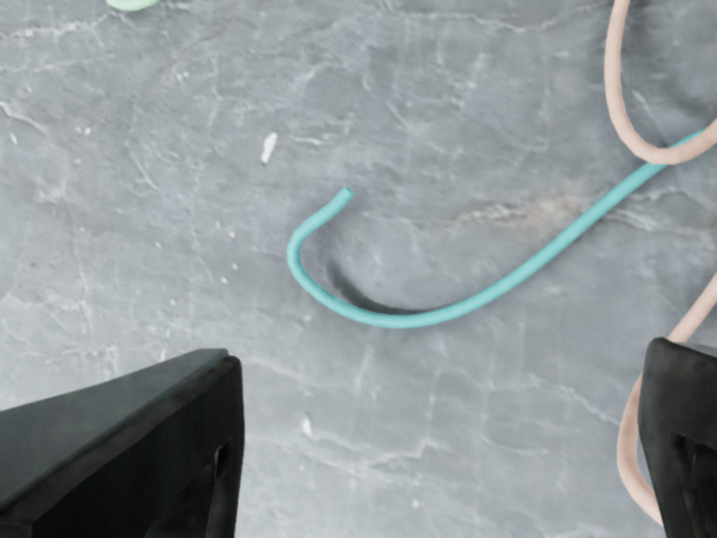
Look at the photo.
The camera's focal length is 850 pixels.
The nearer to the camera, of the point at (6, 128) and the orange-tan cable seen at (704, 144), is the orange-tan cable seen at (704, 144).
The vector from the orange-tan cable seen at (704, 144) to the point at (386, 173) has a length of 0.090 m.
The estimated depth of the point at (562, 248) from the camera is 0.222 m.
